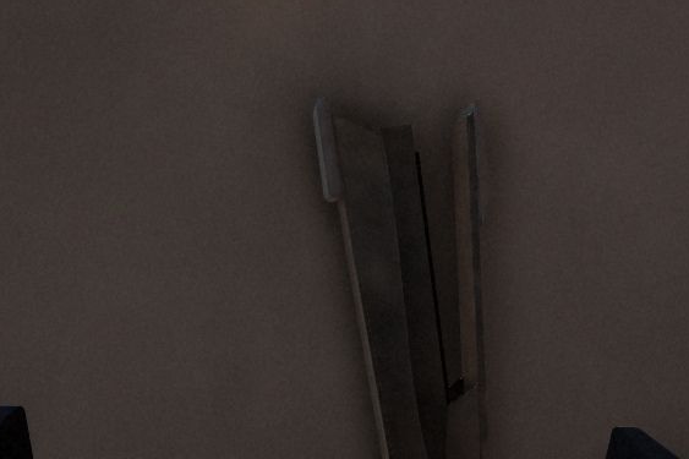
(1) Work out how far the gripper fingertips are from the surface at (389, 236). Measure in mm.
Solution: 80
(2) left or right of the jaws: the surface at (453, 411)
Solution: right
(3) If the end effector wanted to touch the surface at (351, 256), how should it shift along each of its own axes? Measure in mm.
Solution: right 7, down 20 and forward 77
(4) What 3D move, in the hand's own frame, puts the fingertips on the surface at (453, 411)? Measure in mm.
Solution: right 29, down 47 and forward 59
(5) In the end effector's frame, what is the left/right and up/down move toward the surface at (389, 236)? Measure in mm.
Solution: right 15 and down 14
